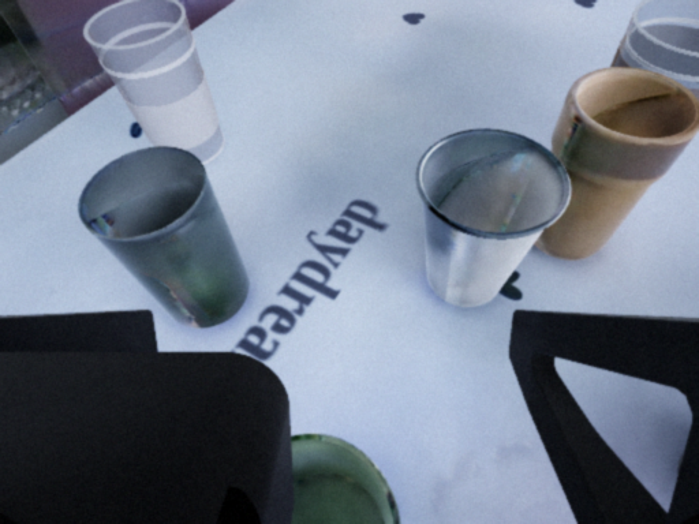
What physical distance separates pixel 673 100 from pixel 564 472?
0.26 meters

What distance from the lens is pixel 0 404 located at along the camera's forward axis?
0.121 feet

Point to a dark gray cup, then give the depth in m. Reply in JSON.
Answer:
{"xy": [134, 208], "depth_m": 0.279}

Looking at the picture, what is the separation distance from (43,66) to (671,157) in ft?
5.20

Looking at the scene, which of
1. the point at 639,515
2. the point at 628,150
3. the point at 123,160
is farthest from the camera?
the point at 123,160

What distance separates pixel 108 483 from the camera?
1.04 inches

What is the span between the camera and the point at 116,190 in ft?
0.86

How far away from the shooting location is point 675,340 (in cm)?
6.4

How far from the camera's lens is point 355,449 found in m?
0.19

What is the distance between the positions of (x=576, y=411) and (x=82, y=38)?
52.76 inches

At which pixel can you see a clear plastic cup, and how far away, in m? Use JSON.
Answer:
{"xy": [176, 92], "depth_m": 0.345}

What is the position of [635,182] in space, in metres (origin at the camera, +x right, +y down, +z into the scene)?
(0.163, -0.045, 0.248)

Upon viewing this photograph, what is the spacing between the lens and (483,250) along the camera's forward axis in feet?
0.77

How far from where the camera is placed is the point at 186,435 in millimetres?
30

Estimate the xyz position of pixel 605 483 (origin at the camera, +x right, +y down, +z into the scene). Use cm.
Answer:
(5.1, 4.4, 8.6)

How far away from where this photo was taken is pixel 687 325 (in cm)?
6.1

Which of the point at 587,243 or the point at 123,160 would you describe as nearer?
the point at 123,160

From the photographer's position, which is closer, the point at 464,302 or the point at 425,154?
the point at 425,154

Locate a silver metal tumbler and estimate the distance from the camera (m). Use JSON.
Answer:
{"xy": [500, 173], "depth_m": 0.280}

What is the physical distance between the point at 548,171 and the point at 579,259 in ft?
0.35
